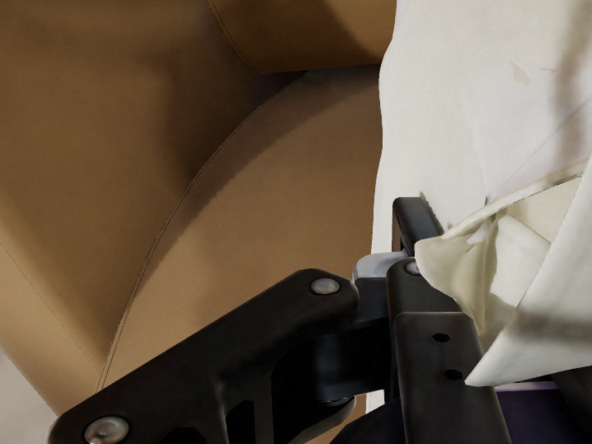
what is distance of point (555, 333) to the camera
Use centimetres.
7.3

What's the distance between point (410, 126) and point (555, 333)? Use centimetres.
11.1

Can you tell how far point (382, 317) is from the camera? Use centimetres.
12.1

Say whether point (410, 126) sits closer to the lens than point (549, 342) does. Write 1 for yes and 0 for no.
0

Figure out whether point (501, 250) or point (426, 153) is nearer the camera.
point (501, 250)

Please report the distance between the lens and point (223, 322). Use centimetres.
10.9

